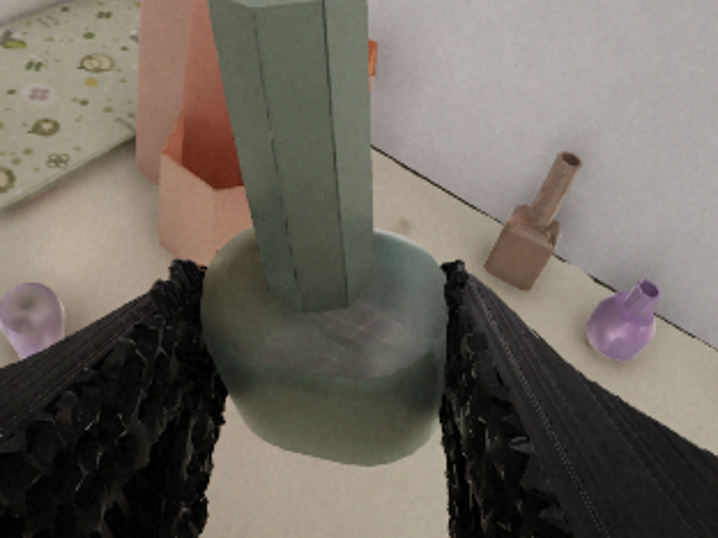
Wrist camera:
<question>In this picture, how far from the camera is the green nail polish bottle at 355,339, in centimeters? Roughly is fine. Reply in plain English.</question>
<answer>Close to 7 cm.</answer>
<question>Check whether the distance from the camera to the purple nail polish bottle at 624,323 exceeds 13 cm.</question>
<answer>Yes.</answer>
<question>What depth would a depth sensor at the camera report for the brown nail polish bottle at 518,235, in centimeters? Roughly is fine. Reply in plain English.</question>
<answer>Approximately 30 cm.</answer>
